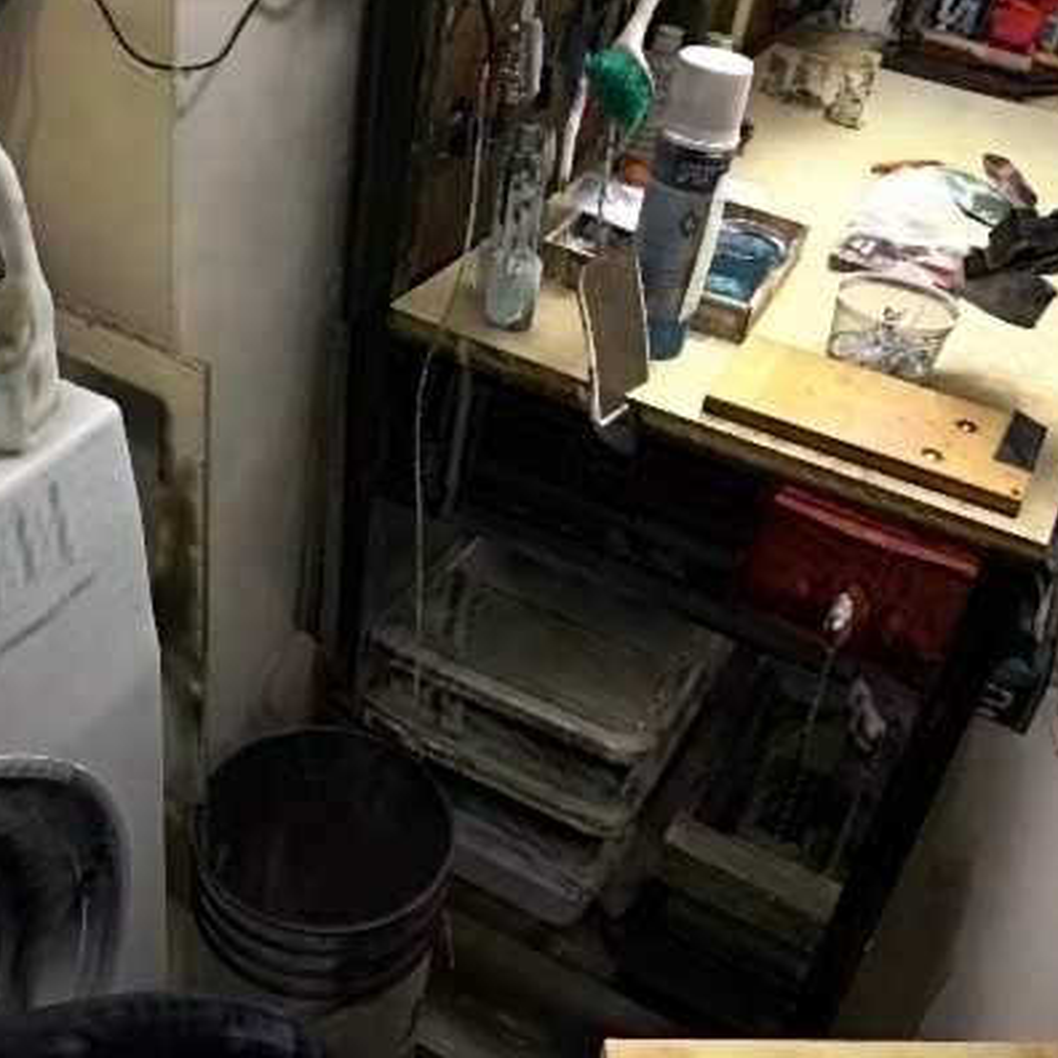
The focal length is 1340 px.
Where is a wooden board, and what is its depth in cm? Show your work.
Position in the image: (968, 444)
Endpoints: (727, 368), (1033, 470)
Apparent span = √((1033 - 727)² + (470 - 368)²) = 323 px
Actual span ≈ 26.0 cm
Distance from the camera = focal length · actual span / apparent span = 1340 · 26.0 / 323 = 107.9 cm
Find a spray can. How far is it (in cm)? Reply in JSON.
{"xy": [671, 247], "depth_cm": 113.8}
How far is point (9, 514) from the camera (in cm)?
84.2
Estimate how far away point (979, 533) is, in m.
1.05
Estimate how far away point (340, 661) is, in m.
1.47
